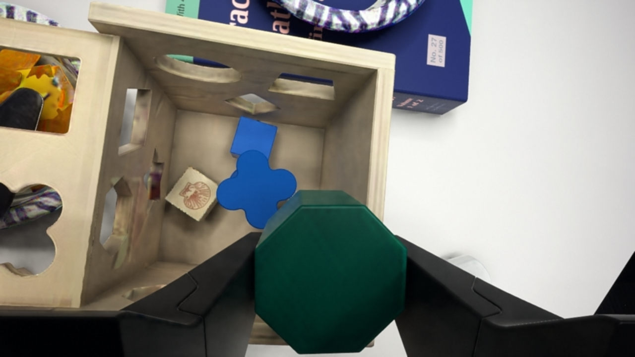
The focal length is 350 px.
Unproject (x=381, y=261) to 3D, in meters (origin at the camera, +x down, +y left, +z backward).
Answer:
(0.020, -0.016, -0.086)

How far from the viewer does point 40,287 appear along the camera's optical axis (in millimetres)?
148

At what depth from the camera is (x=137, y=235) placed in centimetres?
21.8

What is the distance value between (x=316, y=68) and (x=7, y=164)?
0.142 meters

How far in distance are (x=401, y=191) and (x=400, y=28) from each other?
137 mm

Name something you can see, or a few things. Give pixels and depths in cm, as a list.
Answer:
- orange chip (37, 73): 25.1 cm
- blue block (253, 184): 19.4 cm
- wooden block (199, 201): 25.5 cm
- green block (335, 240): 8.6 cm

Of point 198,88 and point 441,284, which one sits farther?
point 198,88

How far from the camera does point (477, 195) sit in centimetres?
33.0

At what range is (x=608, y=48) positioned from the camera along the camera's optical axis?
36.9cm

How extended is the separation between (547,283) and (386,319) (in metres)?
0.327

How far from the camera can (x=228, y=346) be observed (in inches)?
2.87

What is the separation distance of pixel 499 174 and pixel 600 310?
1.307 meters

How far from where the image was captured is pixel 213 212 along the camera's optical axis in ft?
0.927

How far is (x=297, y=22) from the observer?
0.266m

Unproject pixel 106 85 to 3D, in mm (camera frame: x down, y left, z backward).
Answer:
(-42, 95, -158)

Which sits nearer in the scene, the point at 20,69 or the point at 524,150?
the point at 20,69

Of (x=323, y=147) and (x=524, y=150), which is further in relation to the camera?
(x=524, y=150)

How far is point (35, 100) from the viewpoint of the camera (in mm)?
230
